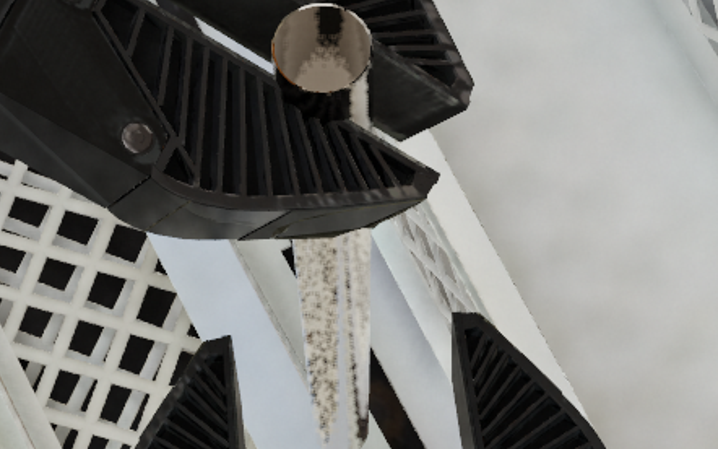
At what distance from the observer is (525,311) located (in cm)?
42.9

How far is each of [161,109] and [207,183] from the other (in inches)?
0.51

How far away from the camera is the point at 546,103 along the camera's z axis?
22.86 inches

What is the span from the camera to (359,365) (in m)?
0.39

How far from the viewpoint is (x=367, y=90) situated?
10.25 inches

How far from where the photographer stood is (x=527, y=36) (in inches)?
23.24

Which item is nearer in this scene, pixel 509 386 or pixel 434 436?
pixel 509 386

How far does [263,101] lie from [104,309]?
0.34 metres

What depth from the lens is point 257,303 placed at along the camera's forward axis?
52.9cm

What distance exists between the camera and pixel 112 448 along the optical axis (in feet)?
1.86

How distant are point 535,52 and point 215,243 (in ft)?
0.45

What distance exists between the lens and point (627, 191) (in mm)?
568

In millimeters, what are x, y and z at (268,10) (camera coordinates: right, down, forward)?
(-14, -34, 269)

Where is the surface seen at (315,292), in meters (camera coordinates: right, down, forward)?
(-0.009, 0.014, 0.339)

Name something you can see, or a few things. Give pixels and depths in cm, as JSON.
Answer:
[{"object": "speckled pole", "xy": [337, 335], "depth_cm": 36.4}]

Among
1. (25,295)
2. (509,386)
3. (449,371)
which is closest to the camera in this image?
(509,386)

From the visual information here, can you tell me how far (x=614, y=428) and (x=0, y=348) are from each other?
0.21m

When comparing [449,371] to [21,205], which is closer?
[449,371]
